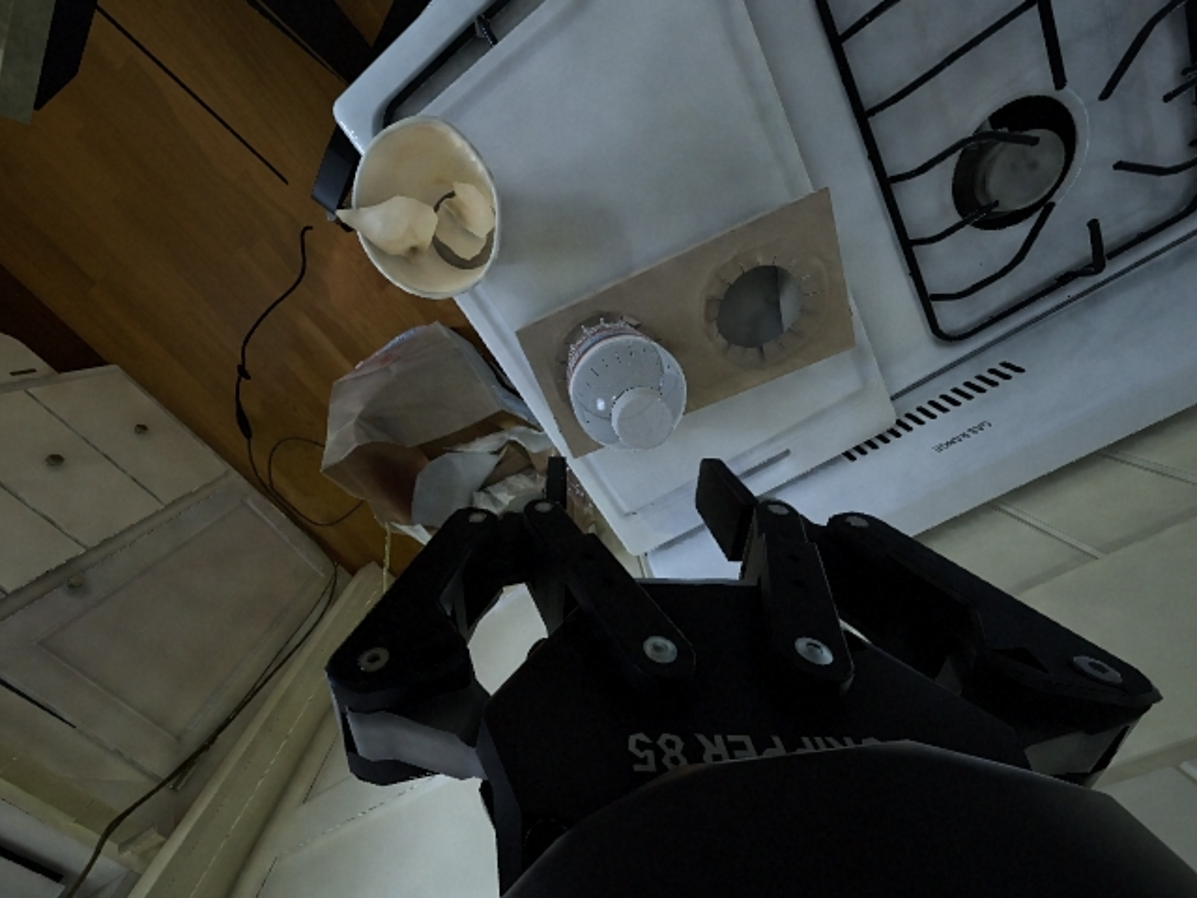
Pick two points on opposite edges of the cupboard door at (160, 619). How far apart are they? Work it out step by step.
Real size ≈ 48.7 cm
Edge pixels: (98, 563), (246, 697)
Apparent size = √((246 − 98)² + (697 − 563)²) = 200 px
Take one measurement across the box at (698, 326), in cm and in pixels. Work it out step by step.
Real size ≈ 11.0 cm
Edge pixels: (669, 254), (727, 398)
Apparent size = √((727 − 669)² + (398 − 254)²) = 155 px
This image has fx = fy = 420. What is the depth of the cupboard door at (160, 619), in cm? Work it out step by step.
Depth = focal length × real size ÷ apparent size = 420 × 48.7 ÷ 200 = 102.3 cm
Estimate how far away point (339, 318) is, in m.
1.310
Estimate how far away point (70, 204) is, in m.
1.219
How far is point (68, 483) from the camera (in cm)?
107.1
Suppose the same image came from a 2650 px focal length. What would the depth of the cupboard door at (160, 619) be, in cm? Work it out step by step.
Depth = focal length × real size ÷ apparent size = 2650 × 48.7 ÷ 200 = 645.3 cm
